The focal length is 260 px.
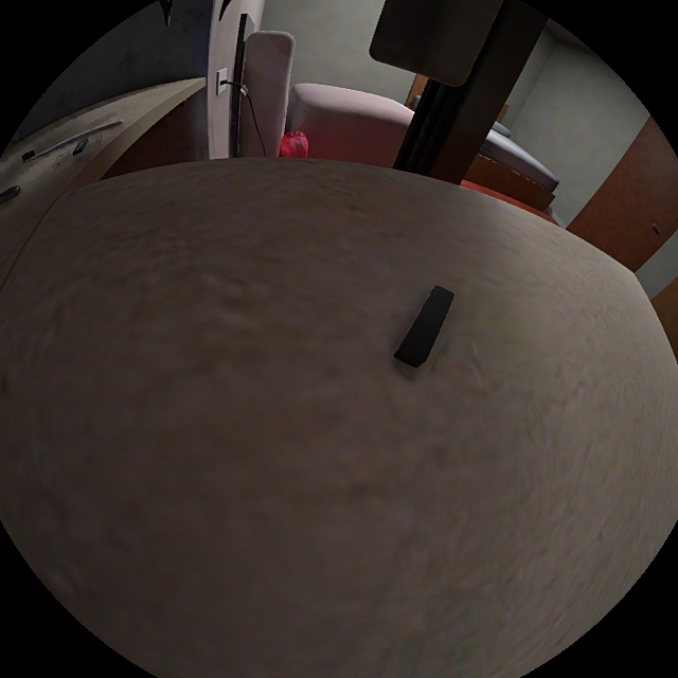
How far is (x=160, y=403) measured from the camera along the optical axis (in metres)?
0.062

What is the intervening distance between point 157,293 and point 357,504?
0.093 meters

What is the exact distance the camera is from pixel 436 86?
0.294 meters

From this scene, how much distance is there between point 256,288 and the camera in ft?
0.286

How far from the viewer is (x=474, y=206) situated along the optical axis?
0.551 feet

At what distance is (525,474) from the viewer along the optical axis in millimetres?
74

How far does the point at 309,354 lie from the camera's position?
0.080 m

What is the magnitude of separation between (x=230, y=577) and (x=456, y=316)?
119mm

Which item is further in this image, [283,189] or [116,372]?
[283,189]

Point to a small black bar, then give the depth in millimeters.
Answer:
(436, 299), 98 millimeters

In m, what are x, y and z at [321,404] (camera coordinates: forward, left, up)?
(0.073, 0.005, -0.018)

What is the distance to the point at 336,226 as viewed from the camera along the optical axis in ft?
0.371

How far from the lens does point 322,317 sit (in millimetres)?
87

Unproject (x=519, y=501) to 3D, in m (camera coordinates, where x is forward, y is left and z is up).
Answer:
(0.068, -0.066, -0.060)

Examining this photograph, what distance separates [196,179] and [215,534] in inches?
6.32

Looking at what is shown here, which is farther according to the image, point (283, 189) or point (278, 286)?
point (283, 189)

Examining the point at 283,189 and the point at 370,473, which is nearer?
the point at 370,473

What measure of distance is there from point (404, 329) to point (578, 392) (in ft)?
0.375
